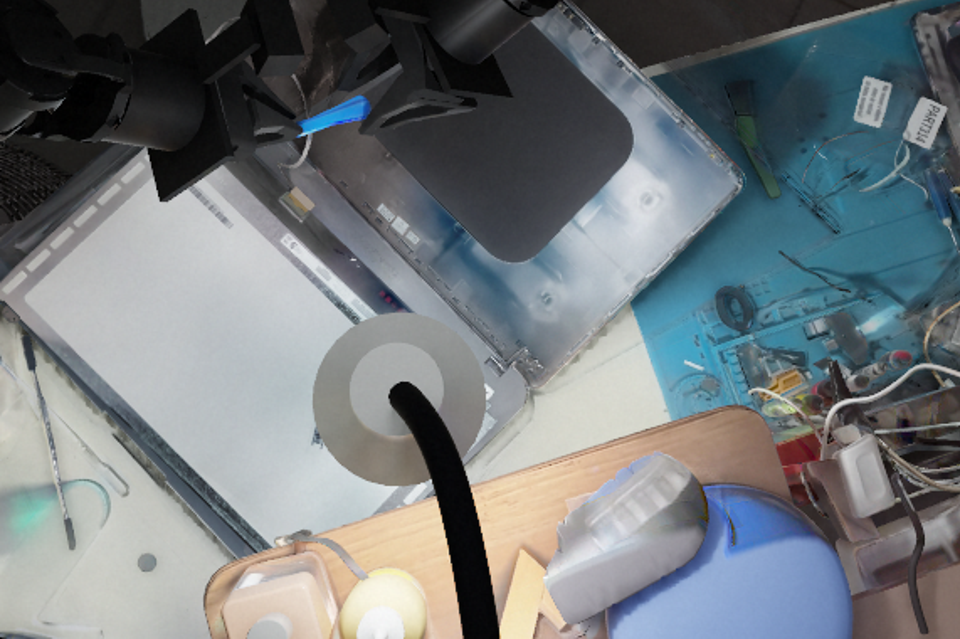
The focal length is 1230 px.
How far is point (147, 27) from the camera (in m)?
1.687
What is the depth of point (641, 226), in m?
0.958
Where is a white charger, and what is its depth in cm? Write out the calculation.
Pixel: (843, 473)
Edges: (812, 487), (884, 465)
Apparent span = √((884 − 812)² + (487 − 465)²) = 75 px
Real span ≈ 5.3 cm
Distance = focal length × real span ÷ apparent span = 1230 × 5.3 ÷ 75 = 86.9 cm
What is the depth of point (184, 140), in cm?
75.0
